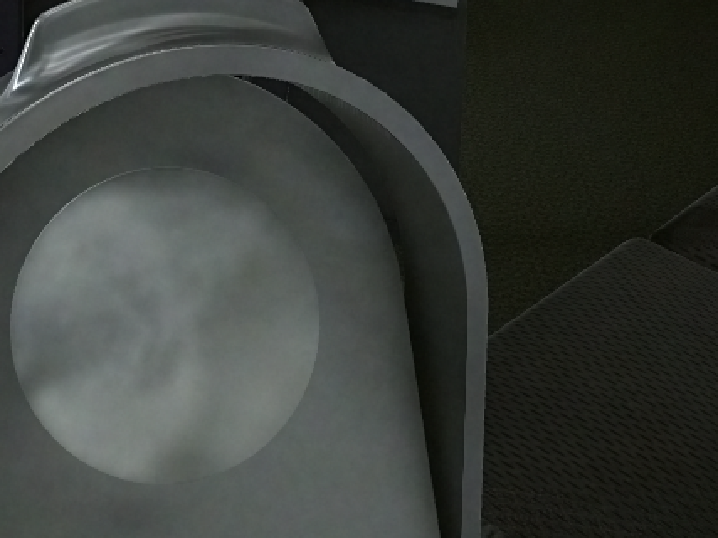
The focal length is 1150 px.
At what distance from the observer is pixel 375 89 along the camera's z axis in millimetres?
202

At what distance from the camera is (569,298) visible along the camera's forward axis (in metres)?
1.36

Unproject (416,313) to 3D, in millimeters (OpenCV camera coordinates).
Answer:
(12, 9, 245)

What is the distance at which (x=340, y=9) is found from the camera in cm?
118.8

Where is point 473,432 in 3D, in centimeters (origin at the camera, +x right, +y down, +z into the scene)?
(2.3, 3.3, 23.5)

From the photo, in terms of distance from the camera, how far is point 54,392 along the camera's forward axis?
0.21 meters

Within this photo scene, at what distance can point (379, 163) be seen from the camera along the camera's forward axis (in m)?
0.23

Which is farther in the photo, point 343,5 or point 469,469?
point 343,5

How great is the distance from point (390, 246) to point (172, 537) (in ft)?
0.24

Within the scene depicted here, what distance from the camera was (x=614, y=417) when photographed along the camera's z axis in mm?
1156

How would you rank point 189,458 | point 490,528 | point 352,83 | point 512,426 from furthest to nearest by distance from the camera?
1. point 512,426
2. point 490,528
3. point 189,458
4. point 352,83

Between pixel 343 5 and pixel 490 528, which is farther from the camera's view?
pixel 343 5

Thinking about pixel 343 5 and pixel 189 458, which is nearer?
pixel 189 458

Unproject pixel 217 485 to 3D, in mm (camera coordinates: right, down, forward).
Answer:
(-27, 42, 225)

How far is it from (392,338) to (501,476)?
33.29 inches

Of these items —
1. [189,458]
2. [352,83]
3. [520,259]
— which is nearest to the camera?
[352,83]

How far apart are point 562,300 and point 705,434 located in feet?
0.87

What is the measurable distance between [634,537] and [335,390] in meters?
0.85

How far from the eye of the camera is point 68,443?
0.21 metres

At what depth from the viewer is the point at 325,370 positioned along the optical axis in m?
0.24

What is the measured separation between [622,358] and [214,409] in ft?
3.51

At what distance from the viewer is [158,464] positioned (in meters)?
0.22

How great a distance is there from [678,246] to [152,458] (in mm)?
1397
